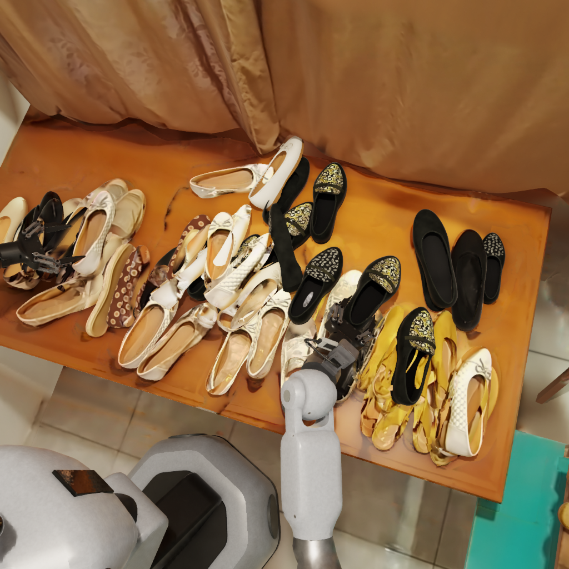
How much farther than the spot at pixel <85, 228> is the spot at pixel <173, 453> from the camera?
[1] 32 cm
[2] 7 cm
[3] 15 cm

1

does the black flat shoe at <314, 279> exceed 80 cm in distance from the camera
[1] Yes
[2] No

1

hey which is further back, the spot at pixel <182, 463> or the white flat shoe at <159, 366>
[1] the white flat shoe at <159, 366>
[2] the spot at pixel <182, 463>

2

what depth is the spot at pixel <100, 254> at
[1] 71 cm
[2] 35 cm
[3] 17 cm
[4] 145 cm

4

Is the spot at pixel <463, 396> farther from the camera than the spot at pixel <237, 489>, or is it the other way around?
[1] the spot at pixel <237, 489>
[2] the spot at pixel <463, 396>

1

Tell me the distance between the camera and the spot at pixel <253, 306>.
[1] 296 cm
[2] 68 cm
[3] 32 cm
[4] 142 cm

4

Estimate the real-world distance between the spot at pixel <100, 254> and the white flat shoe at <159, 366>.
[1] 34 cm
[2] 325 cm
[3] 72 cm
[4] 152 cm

1

